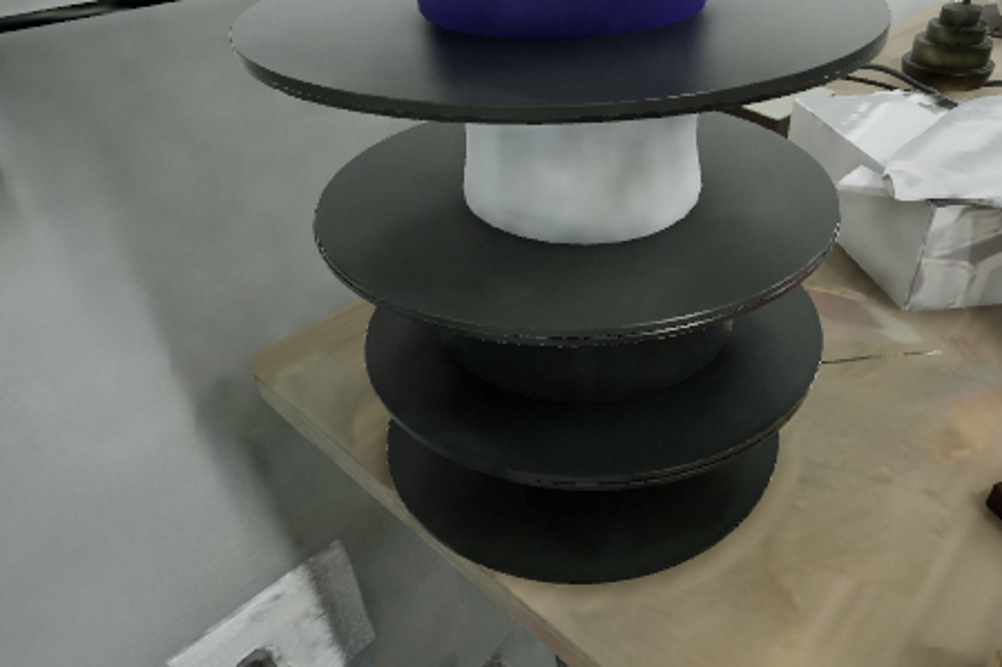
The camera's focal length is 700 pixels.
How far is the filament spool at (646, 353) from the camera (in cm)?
29.3
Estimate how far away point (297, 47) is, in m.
0.187
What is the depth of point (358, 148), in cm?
42.7
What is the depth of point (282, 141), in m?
0.389
